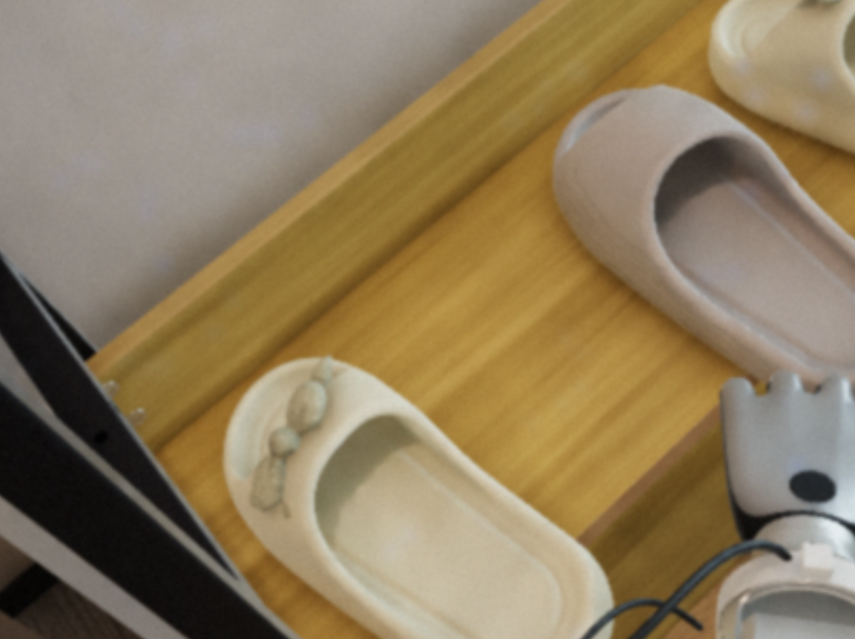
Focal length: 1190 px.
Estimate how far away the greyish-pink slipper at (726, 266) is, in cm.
65.7
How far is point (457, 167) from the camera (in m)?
0.753
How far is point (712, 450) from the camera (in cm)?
103.6
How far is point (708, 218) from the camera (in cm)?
68.3
